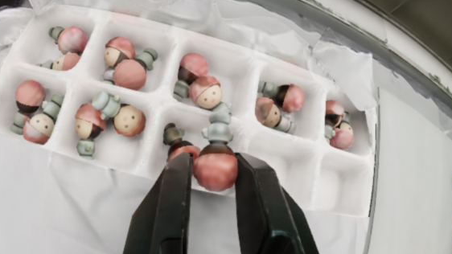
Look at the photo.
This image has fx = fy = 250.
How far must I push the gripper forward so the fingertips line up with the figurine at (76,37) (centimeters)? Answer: ~5 centimetres.
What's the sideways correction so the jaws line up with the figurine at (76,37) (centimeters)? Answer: Left: 8 centimetres.
